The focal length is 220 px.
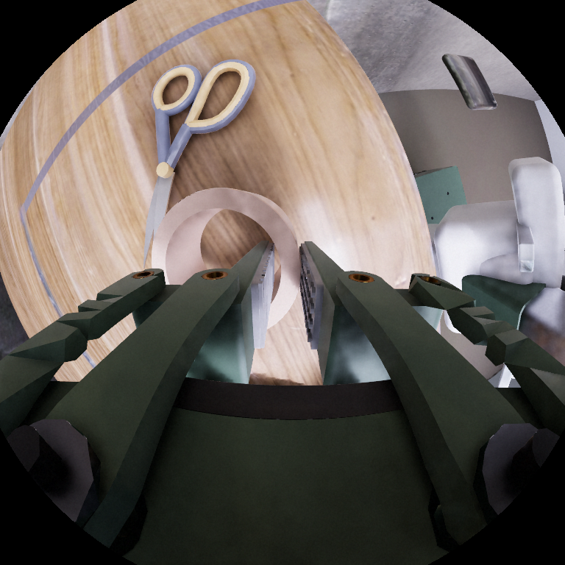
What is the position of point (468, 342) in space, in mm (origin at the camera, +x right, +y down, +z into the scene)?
(1478, 477, 1254)

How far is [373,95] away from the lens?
12.6cm

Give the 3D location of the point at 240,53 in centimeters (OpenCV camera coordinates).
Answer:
(-3.6, -20.0, 11.3)

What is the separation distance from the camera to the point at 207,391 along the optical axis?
23 mm

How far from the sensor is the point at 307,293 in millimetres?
71

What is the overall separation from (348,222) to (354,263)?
3.5 centimetres

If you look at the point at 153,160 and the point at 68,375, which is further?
the point at 68,375

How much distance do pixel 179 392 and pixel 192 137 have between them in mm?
190

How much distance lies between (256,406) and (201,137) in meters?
0.19

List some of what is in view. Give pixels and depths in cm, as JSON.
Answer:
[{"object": "scissors", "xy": [167, 151], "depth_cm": 13.8}, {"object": "pink tape roll", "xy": [184, 254], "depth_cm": 12.3}]

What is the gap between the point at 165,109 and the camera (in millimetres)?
122

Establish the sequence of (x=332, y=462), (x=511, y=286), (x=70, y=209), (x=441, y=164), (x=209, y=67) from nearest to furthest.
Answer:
(x=332, y=462)
(x=209, y=67)
(x=70, y=209)
(x=511, y=286)
(x=441, y=164)

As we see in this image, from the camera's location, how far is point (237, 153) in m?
0.15

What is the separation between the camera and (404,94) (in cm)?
72.9

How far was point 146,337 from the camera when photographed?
2.4 centimetres

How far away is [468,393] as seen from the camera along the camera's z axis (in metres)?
0.01

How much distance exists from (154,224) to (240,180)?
0.08m
